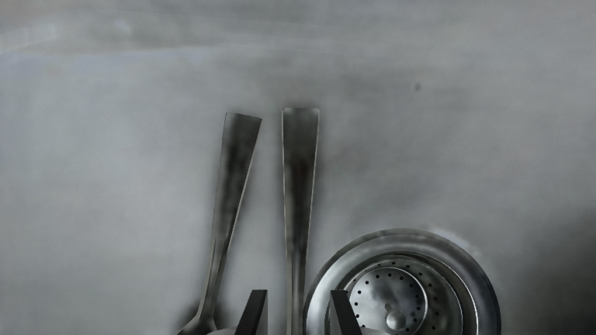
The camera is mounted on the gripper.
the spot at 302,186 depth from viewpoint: 5.9 inches
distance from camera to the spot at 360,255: 6.3 inches
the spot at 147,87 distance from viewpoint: 6.0 inches
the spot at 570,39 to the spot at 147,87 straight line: 8.5 inches
